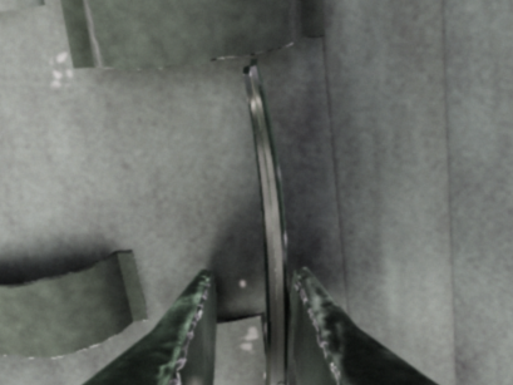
pixel (84, 158) distance from fingertips: 3.9 centimeters
pixel (141, 184) distance from fingertips: 2.7 centimeters
